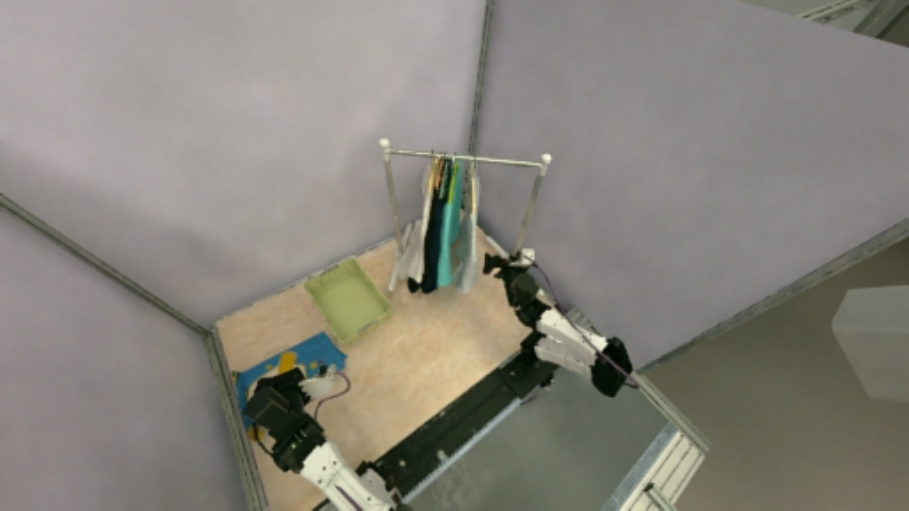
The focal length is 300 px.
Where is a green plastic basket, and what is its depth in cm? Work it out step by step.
Location: (348, 306)
Opposite edges: (323, 316), (374, 282)
Span in pixels = sqrt((374 - 323)^2 + (316 - 282)^2) = 61 px
Physical span ≈ 22.6 cm
Depth = focal length * physical span / span in pixels = 300 * 22.6 / 61 = 111.1 cm
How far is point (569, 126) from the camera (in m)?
0.905
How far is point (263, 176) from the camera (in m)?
0.892
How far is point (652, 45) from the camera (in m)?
0.657
